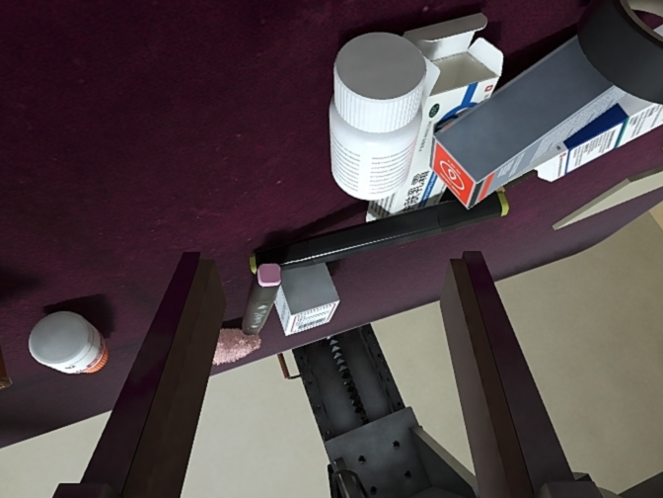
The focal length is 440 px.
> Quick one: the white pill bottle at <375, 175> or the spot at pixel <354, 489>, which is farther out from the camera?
The spot at pixel <354, 489>
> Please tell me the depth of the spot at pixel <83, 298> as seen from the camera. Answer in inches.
Approx. 9.4 inches
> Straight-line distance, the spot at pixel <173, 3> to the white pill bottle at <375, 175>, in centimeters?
Approx. 8.4 centimeters
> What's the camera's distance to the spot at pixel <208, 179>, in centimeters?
Approx. 18.7 centimeters
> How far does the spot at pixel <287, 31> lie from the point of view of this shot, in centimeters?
Approx. 13.7 centimeters
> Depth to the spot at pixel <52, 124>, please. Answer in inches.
Approx. 5.4 inches
